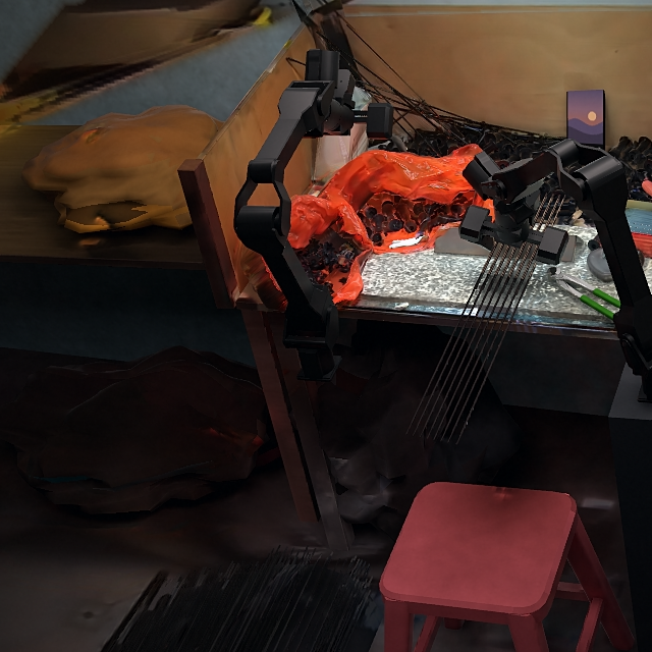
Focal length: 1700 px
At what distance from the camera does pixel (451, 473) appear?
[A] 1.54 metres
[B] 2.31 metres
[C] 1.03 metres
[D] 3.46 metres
D

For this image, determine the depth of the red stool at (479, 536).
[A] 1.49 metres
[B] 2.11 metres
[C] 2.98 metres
C

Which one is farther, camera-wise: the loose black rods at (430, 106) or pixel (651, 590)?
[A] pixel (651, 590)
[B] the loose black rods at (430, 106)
B

